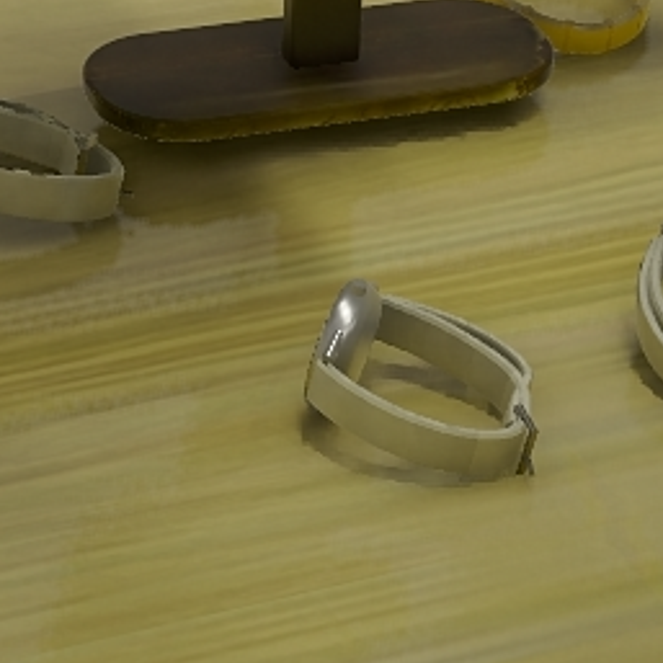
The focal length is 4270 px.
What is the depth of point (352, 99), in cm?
113.4
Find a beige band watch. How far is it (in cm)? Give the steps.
Pixel: (437, 447)
Opposite edges: (317, 340), (536, 433)
Size in pixels = √((536 − 317)² + (433 − 340)²) = 238 px
Actual size ≈ 5.6 cm
Distance from the camera = focal length × actual size / size in pixels = 4270 × 5.6 / 238 = 100.5 cm
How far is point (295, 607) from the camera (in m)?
0.95
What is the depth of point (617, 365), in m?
1.05
